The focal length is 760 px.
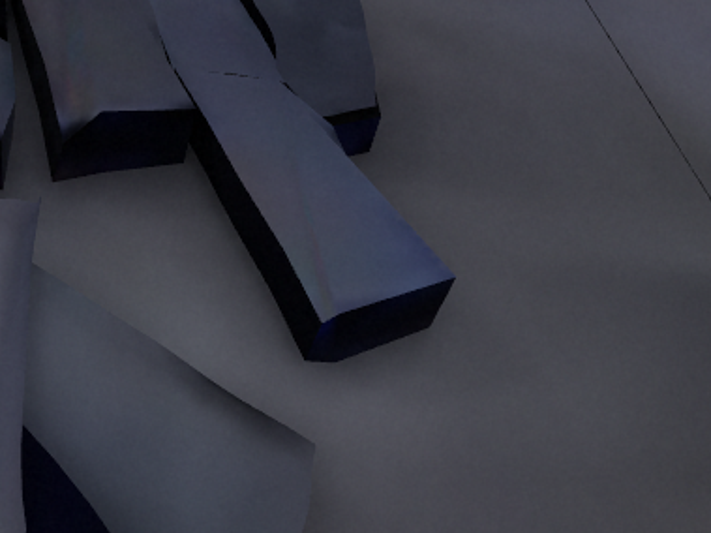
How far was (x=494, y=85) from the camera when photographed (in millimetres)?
476

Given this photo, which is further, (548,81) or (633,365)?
(548,81)

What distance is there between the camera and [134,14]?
359mm

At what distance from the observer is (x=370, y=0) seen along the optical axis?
501mm

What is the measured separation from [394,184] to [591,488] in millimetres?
166

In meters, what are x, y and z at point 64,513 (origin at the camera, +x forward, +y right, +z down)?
(0.169, -0.069, 0.058)

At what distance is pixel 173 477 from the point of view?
0.20m

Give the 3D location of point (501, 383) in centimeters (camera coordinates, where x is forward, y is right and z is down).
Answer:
(30.8, 5.7, 4.8)

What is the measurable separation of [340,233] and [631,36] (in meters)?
0.38

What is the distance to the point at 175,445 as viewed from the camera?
0.691ft

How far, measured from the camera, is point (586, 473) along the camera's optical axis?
290 mm

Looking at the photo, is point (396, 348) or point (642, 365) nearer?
point (396, 348)

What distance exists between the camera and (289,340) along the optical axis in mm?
287

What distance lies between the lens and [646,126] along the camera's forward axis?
0.50 metres

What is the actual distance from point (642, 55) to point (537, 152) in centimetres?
18.0

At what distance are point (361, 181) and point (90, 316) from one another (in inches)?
5.30
